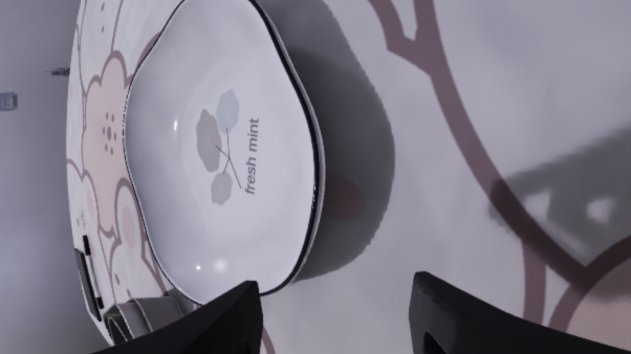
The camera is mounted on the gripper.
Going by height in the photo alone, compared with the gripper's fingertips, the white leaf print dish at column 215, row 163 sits higher.
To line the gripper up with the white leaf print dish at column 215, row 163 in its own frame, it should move 8.4 centimeters to the left and 1.1 centimeters down.
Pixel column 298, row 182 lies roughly 10.8 centimeters from the fingertips.
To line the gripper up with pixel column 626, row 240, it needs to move 12.2 centimeters to the right.
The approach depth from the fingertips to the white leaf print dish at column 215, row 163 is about 15.0 centimeters.
